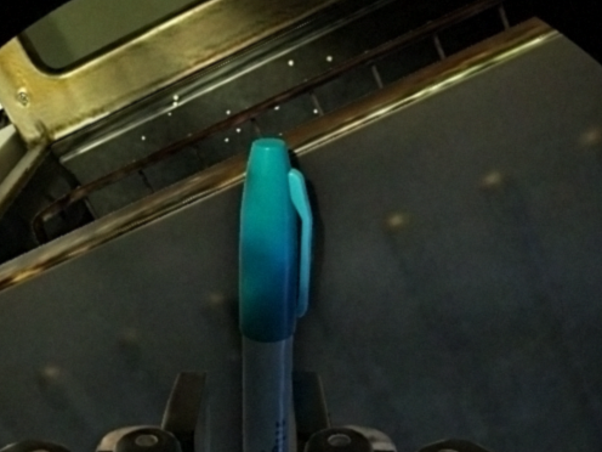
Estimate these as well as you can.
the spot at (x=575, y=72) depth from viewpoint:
8 inches
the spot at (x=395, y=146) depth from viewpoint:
8 inches
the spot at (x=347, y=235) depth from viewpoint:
9 inches
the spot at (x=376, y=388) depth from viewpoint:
10 inches
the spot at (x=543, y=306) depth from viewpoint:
9 inches
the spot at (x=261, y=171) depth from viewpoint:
8 inches
